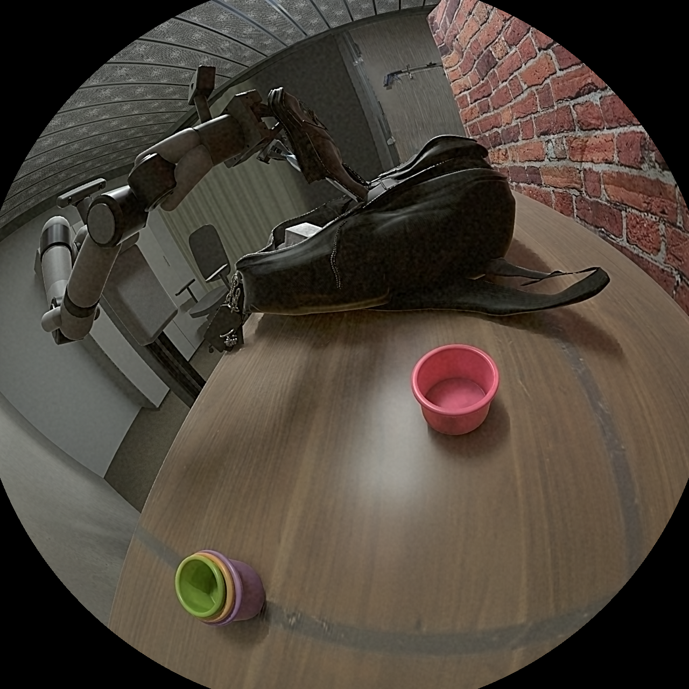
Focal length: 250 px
Operator: What is the distance between the camera and the black backpack @ x=433, y=252?
Robot: around 26.5 cm
Operator: Depth-wise, which is further back, the spot at x=609, y=306 or the orange cup @ x=229, y=604?
Robot: the spot at x=609, y=306
Operator: Pick the nearer of the pink round container @ x=452, y=377 and the purple round container @ x=252, y=606.
Robot: the purple round container
Operator: I'd like the distance from the camera to the green round container @ x=196, y=582.
Robot: around 11.0 cm
Operator: What is the distance between the black backpack @ x=433, y=252 and the orange cup @ x=229, y=604, measured point to point?
Robot: around 36.7 cm
Operator: I'd like to know the distance between the purple round container @ x=252, y=606 and the pink round container @ x=452, y=377.
Robot: around 25.4 cm
